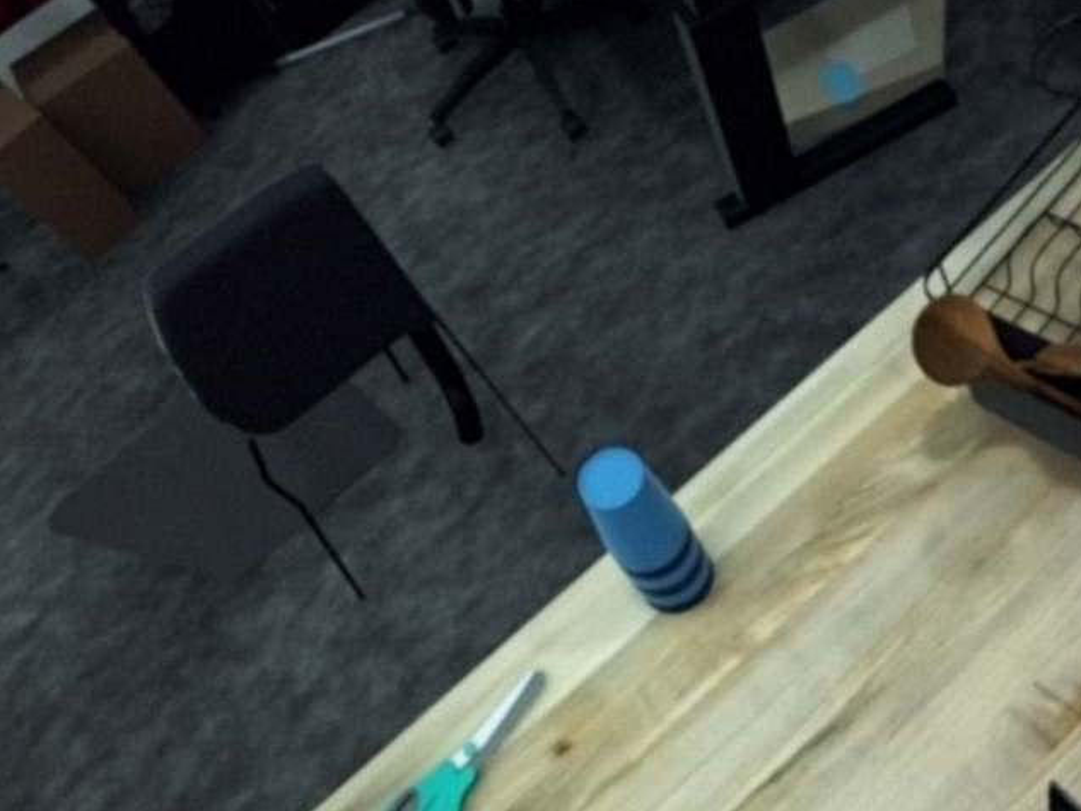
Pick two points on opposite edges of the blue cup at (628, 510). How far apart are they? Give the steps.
True size ≈ 6.5 cm
Opposite edges: (601, 534), (660, 484)
Size in the image = √((660 - 601)² + (534 - 484)²) = 77 px
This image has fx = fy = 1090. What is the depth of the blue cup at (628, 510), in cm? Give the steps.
Depth = focal length · true size / size in the image = 1090 · 6.5 / 77 = 92.0 cm
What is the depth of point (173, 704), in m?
2.165
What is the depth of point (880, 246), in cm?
225.3
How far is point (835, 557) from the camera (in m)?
0.996
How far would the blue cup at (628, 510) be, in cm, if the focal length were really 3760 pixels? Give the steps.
Depth = focal length · true size / size in the image = 3760 · 6.5 / 77 = 317.4 cm
